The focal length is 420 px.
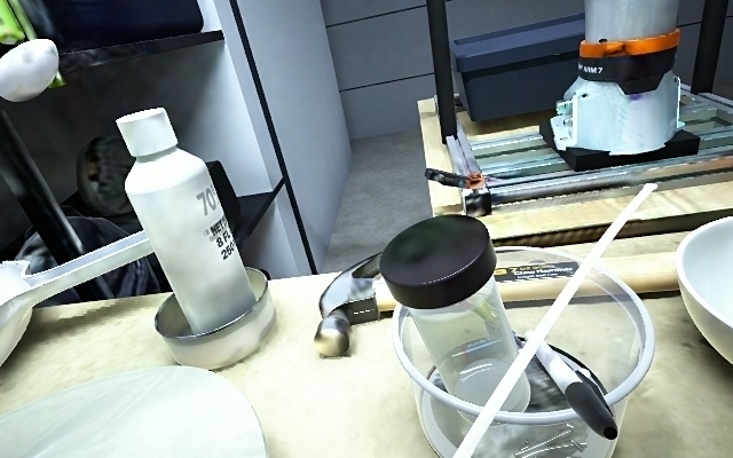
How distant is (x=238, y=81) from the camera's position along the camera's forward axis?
140.2cm

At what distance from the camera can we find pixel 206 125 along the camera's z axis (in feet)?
4.848

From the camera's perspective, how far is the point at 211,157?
153.2 centimetres

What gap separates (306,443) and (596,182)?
0.573m

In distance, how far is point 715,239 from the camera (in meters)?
0.253

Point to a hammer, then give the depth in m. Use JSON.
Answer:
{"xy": [359, 285], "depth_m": 0.319}

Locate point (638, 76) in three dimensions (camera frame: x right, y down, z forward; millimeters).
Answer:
(372, -209, 571)

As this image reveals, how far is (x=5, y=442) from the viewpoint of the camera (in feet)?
0.829

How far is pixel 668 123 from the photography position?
613mm

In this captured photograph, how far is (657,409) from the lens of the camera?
21.1 cm

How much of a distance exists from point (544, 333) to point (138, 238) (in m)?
0.359

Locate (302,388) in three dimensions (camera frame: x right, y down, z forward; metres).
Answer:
(-0.041, 0.103, 0.269)

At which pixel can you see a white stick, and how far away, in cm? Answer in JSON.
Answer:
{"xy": [594, 254], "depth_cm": 22.7}

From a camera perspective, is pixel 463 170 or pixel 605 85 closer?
pixel 605 85

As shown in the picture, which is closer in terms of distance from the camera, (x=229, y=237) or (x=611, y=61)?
(x=229, y=237)

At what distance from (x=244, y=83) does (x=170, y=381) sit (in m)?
1.374

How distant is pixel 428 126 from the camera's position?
1.134m

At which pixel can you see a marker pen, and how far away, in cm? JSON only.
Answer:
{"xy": [588, 399], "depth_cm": 13.5}

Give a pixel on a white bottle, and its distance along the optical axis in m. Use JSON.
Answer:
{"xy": [197, 266], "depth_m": 0.273}

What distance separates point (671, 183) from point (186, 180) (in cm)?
66.7

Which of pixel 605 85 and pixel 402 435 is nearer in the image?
pixel 402 435
